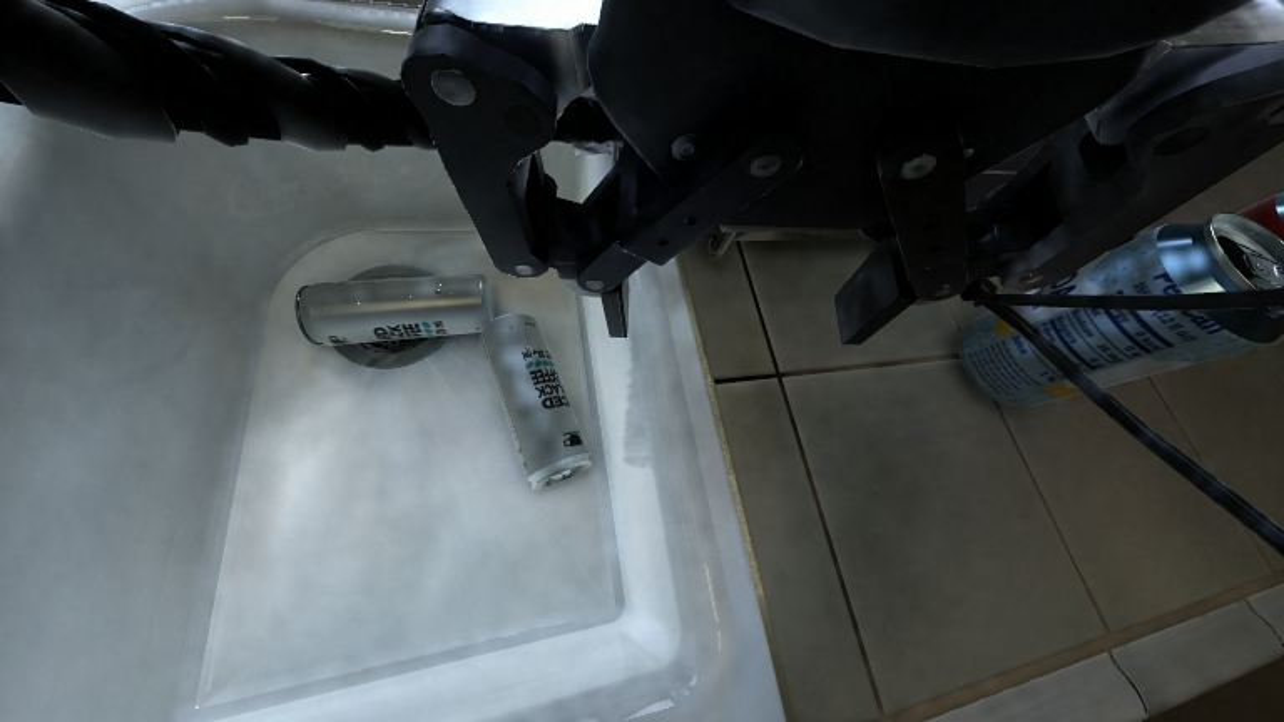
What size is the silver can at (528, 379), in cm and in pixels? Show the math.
True size ≈ 16.2 cm
Edges: (506, 314), (563, 481)
Size in the image = √((563 − 506)² + (481 − 314)²) = 176 px
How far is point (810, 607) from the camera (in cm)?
20.0
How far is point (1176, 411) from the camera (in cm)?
30.7
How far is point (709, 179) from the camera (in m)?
0.071
